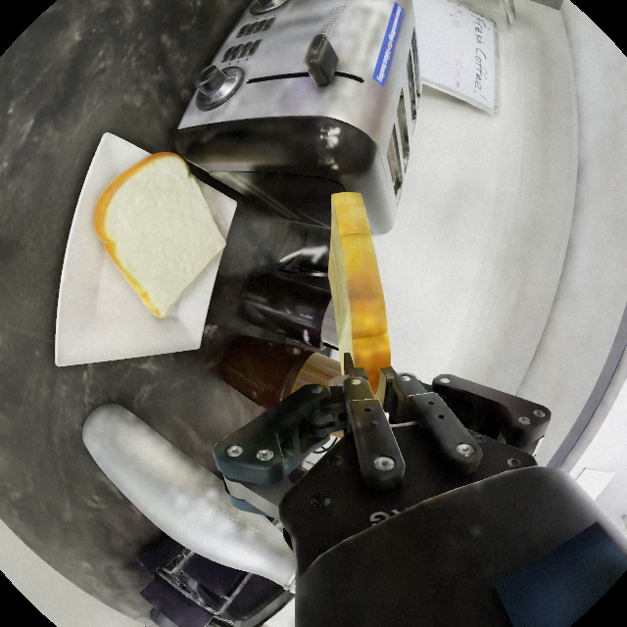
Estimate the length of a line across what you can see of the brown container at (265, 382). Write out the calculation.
Actual span: about 9.6 cm
Edge pixels: (245, 395), (277, 341)
Span in pixels = sqrt((277 - 245)^2 + (395 - 341)^2) = 63 px
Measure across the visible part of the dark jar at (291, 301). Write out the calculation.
Actual span: about 8.3 cm
Edge pixels: (281, 335), (297, 282)
Span in pixels = sqrt((297 - 281)^2 + (335 - 282)^2) = 55 px
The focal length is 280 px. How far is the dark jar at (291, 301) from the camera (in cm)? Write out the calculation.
Distance from the camera = focal length * actual span / span in pixels = 280 * 8.3 / 55 = 42.3 cm
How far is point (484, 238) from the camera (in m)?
0.423
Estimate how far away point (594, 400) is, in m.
0.164
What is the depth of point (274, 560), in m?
0.136
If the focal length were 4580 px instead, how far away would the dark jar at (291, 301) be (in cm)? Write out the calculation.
Distance from the camera = focal length * actual span / span in pixels = 4580 * 8.3 / 55 = 691.2 cm
